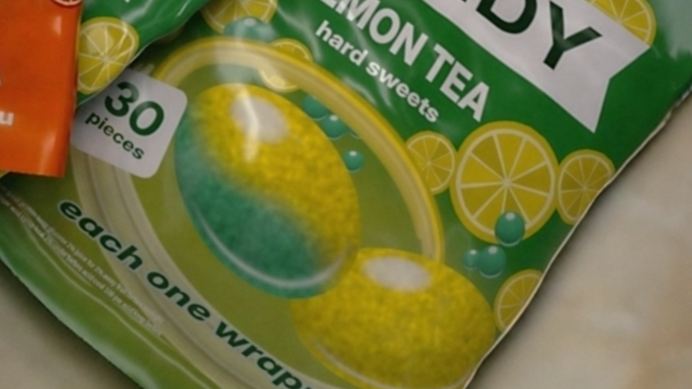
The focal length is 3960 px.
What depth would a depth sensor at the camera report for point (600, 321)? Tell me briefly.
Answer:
Estimated at 91.3 centimeters.
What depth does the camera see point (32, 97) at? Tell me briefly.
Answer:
87.1 centimeters, roughly.
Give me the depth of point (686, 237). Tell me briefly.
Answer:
91.6 centimeters, roughly.
